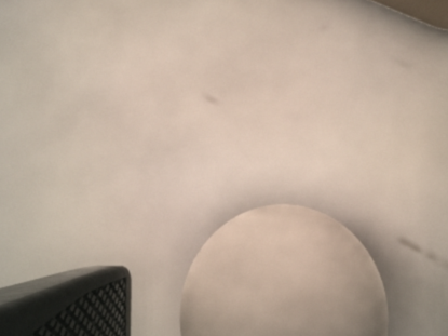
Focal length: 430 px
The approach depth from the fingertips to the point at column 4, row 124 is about 4 centimetres.
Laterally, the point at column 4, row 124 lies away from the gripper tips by 8 centimetres left.
